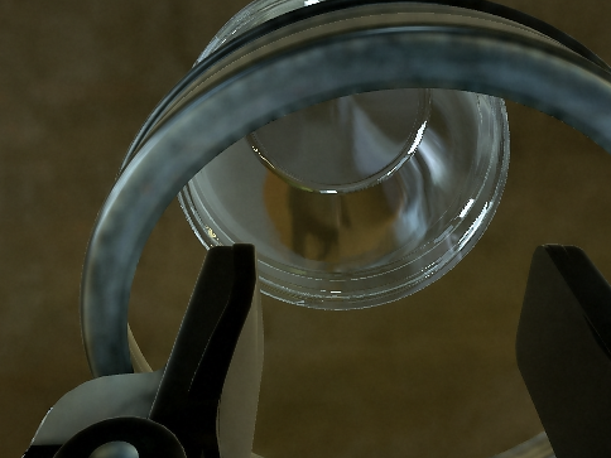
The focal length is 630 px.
The distance from the camera to the silver ring at pixel [219, 109] is 3 inches.
The image puts the spot at [10, 414] at a depth of 11 inches.
The spot at [107, 53] appears at a camera distance of 8 inches.
The image puts the spot at [53, 215] at a depth of 9 inches.
